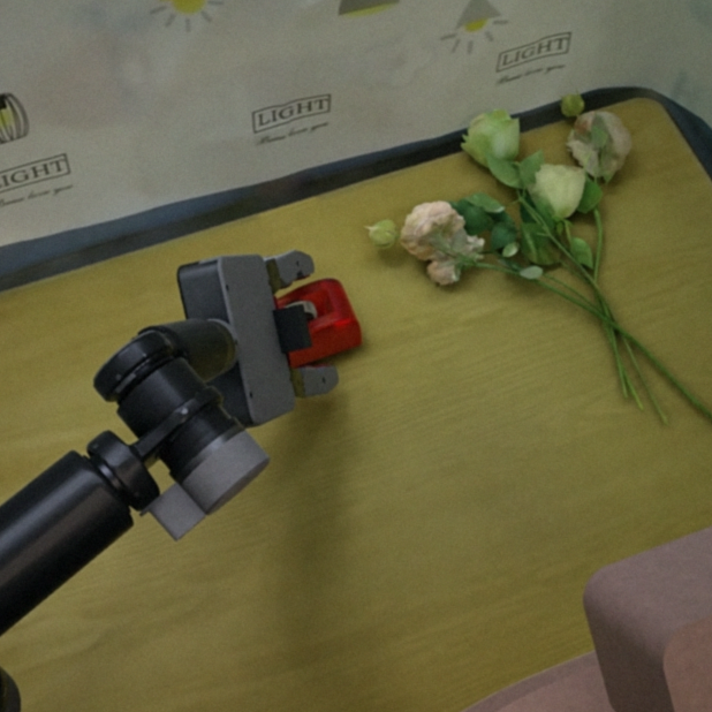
1. Find the distance between the pink peony spray at x=440, y=222 and the camera.
approx. 4 ft
2. Along the viewing direction, how far away is the point at x=62, y=375?
approx. 4 ft
3. Estimate depth: the green rose at x=495, y=144.
approx. 4 ft
4. Checking: how far is the cream rose at x=553, y=187 from my camera right now?
approx. 4 ft
5. What depth does the camera see the point at x=523, y=264 at?
approx. 4 ft
6. Depth reading at the point at x=657, y=289?
approx. 4 ft
7. I want to know how far the point at x=379, y=500 is from the camera.
approx. 4 ft
